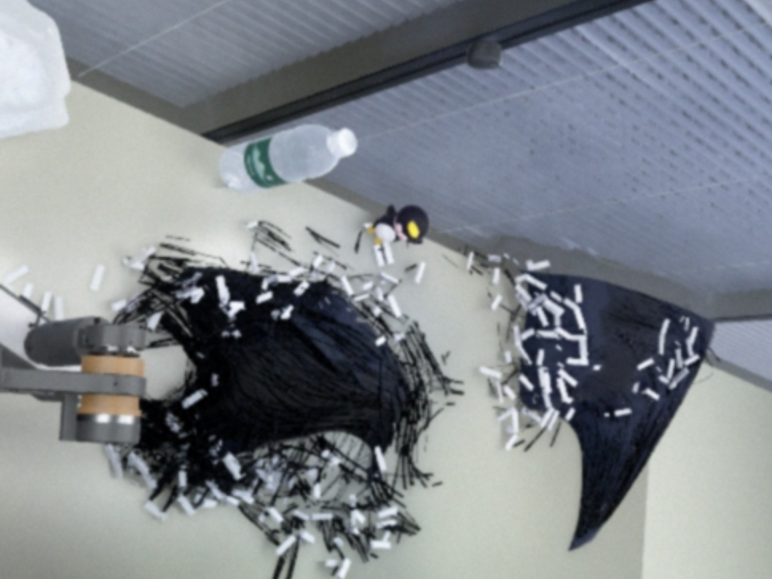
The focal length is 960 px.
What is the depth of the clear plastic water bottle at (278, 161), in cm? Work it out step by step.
Actual span ≈ 6.4 cm
Opposite edges: (270, 135), (285, 184)
Span in the image = √((285 - 270)² + (184 - 135)²) = 51 px
Distance from the camera = focal length · actual span / span in the image = 960 · 6.4 / 51 = 120.5 cm
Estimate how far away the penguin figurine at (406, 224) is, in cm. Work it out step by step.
Actual span ≈ 8.1 cm
Opposite edges: (378, 224), (430, 224)
Span in the image = 430 - 378 = 52 px
Distance from the camera = focal length · actual span / span in the image = 960 · 8.1 / 52 = 149.5 cm
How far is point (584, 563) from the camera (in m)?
1.798
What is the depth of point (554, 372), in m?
1.690
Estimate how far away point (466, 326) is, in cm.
161.4
